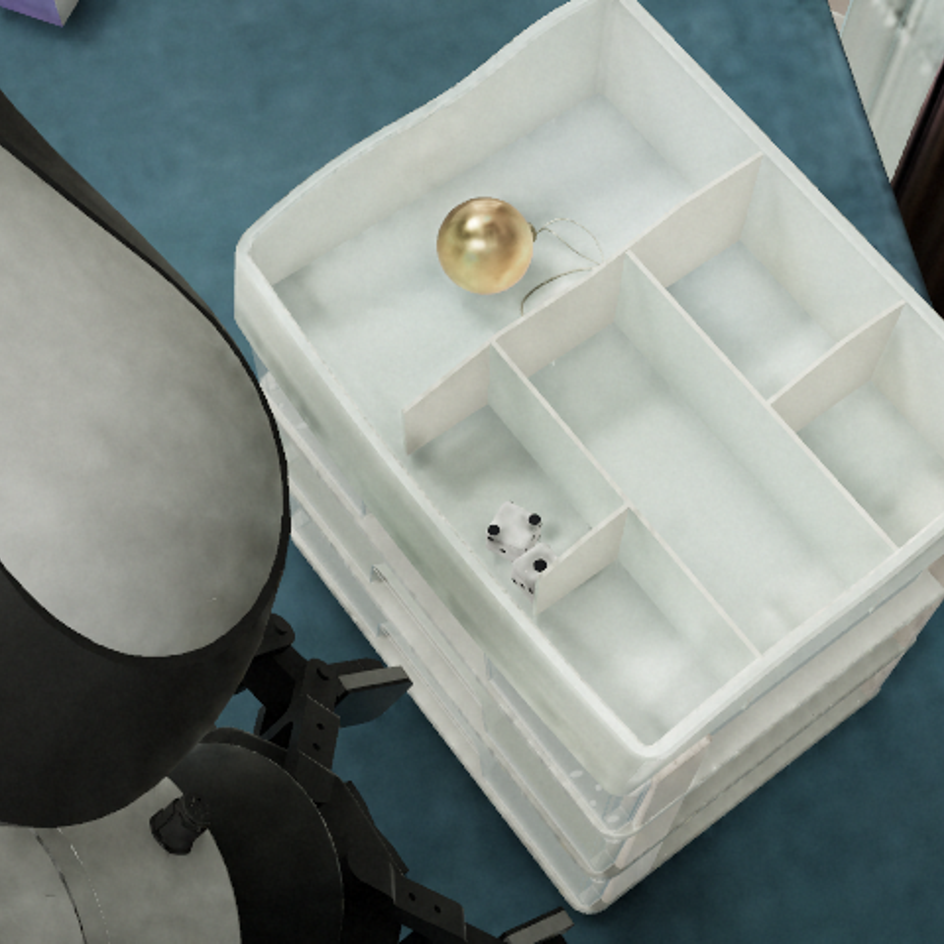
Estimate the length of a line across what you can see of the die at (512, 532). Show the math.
True span ≈ 1.7 cm
Endpoints: (500, 556), (526, 509)
Span in the image = √((526 − 500)² + (556 − 509)²) = 54 px
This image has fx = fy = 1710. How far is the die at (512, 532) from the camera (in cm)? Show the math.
Distance from the camera = focal length × true span ÷ span in the image = 1710 × 1.7 ÷ 54 = 53.8 cm
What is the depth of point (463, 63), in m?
0.845
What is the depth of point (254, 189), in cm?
80.4
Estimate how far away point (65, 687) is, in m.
0.245
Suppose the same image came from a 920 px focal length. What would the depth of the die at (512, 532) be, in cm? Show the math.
Distance from the camera = focal length × true span ÷ span in the image = 920 × 1.7 ÷ 54 = 29.0 cm
